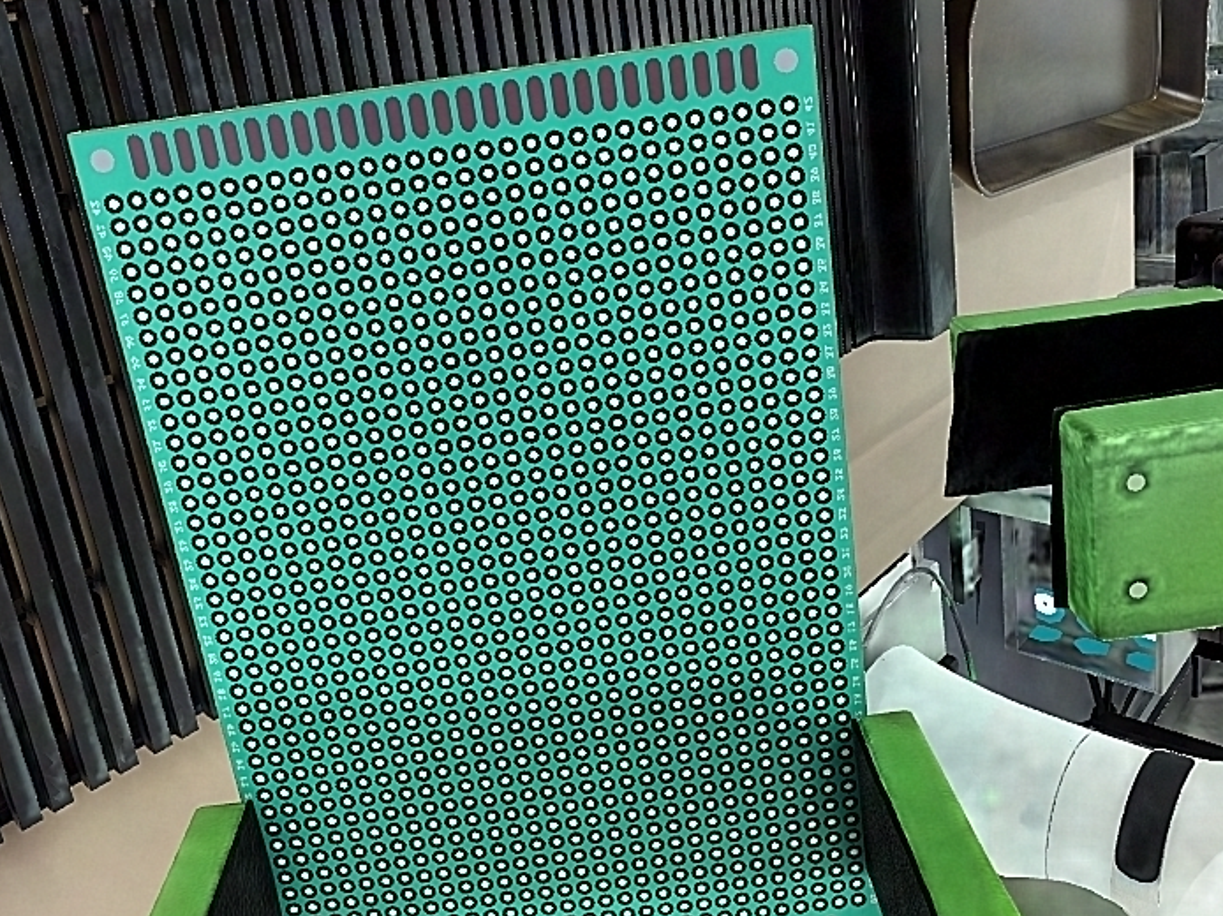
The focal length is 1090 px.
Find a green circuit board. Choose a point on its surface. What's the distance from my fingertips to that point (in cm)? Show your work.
Where the fingertips would meet: pixel (563, 773), depth ~ 15.1 cm
Green circuit board: pixel (448, 506), depth ~ 12.8 cm
Ahead = object depth - fingertip depth = 12.8 - 15.1 = -2.3 cm
Right of the fingertips ~ -1.3 cm
Down from the fingertips ~ -4.1 cm
Distance = sqrt(ahead**2 + right**2 + down**2) = sqrt((-2.3)**2 + (-1.3)**2 + (-4.1)**2) = 4.9 cm
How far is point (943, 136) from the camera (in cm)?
47.2
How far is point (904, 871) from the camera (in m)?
0.117
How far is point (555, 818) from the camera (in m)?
0.140
